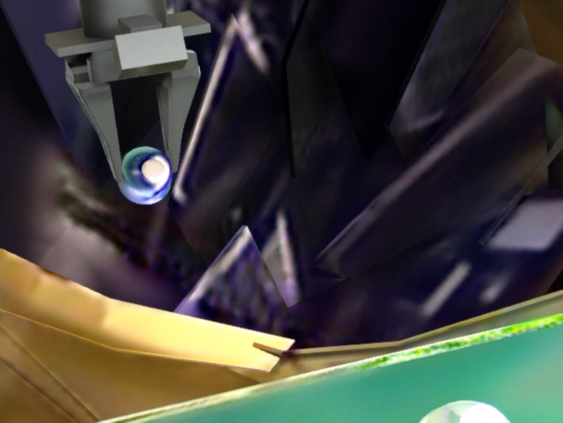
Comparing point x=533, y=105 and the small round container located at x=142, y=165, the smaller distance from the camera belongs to the small round container located at x=142, y=165.
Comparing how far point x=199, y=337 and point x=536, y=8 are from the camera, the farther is point x=536, y=8.
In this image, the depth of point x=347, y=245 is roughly 1.80 meters.
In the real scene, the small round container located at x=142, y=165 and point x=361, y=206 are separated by 0.47 meters, point to point.
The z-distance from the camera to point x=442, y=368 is 1.39 meters.
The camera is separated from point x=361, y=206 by 1.83 meters.
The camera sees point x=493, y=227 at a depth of 1.84 meters.
